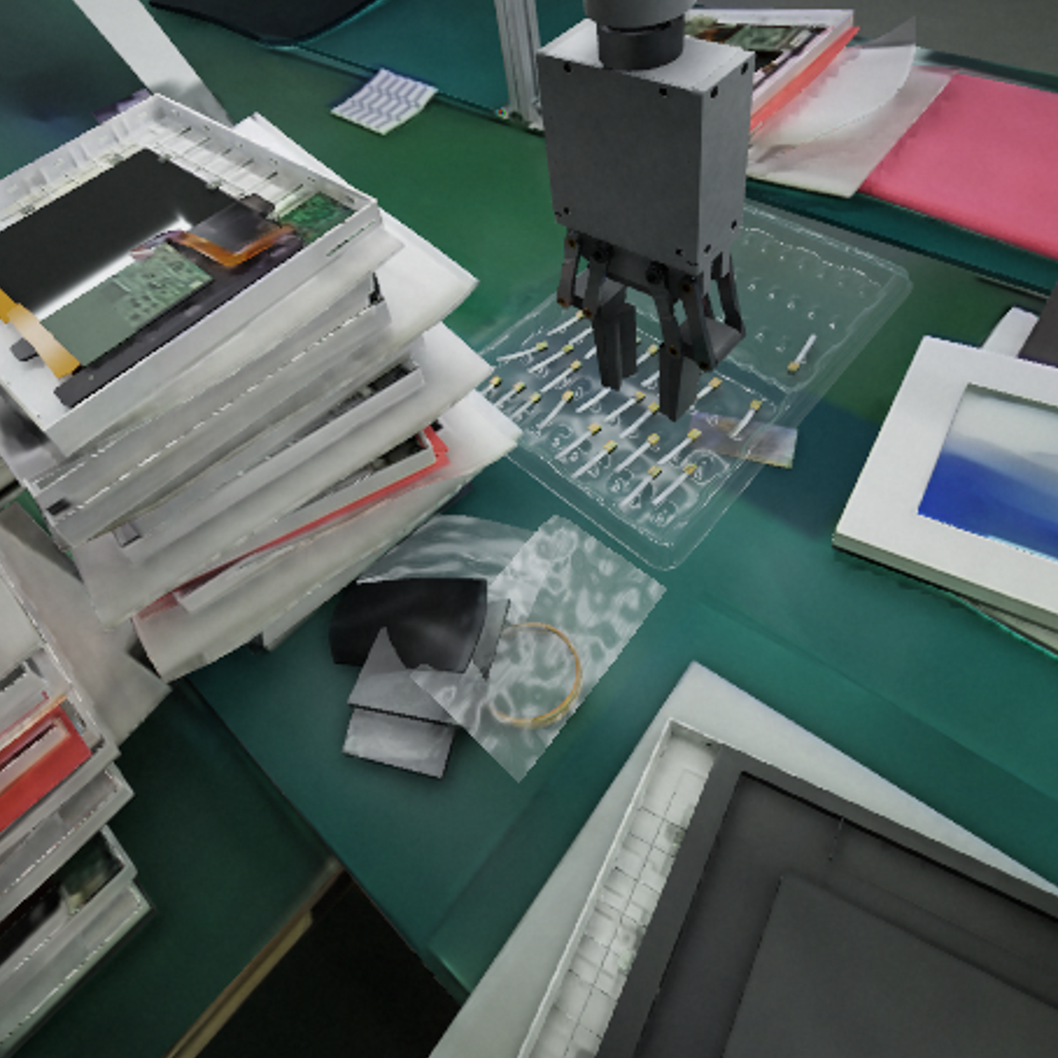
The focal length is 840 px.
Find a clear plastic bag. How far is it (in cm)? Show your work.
Position in the image: (551, 567)
Edge pixels: (464, 729), (617, 553)
Size in the image = √((617 - 464)² + (729 - 553)²) = 233 px
True size ≈ 19.9 cm
Depth = focal length · true size / size in the image = 840 · 19.9 / 233 = 71.7 cm
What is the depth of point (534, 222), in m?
1.112
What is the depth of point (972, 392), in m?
0.756
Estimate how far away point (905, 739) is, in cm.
60.5
